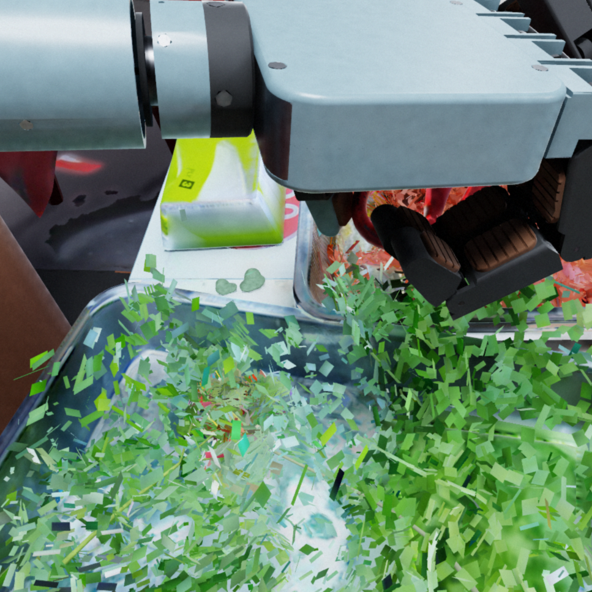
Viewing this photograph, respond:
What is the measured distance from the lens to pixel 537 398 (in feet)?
0.93

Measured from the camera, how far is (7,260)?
0.50 meters

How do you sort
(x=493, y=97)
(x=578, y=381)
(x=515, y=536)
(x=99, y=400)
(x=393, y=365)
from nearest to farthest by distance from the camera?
(x=493, y=97), (x=99, y=400), (x=515, y=536), (x=578, y=381), (x=393, y=365)

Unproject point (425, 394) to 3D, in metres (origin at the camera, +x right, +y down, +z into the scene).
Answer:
(0.074, 0.056, 0.334)

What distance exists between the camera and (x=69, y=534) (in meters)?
0.34

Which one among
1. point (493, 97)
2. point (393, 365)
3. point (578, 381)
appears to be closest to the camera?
point (493, 97)

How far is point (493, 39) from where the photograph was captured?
0.19 m

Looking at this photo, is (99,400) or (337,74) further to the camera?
(99,400)

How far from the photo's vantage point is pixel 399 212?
0.771ft

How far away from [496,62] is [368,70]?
0.04 m

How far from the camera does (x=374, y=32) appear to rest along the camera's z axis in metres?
0.19

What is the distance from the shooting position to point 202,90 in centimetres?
17.6

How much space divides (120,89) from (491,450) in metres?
0.24

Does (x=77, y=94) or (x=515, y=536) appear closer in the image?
(x=77, y=94)

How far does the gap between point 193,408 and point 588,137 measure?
272 mm

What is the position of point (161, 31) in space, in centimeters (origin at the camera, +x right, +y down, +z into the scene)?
(-3.9, -7.6, 17.0)

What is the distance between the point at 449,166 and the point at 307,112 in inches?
1.84

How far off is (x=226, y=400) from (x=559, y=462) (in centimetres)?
17.9

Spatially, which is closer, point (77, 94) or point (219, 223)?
point (77, 94)

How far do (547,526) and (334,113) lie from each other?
0.872ft

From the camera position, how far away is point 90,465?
354 mm

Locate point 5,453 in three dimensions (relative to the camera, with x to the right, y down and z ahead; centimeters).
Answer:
(-15.7, 8.5, 33.3)

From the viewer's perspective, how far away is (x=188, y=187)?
1.498 feet
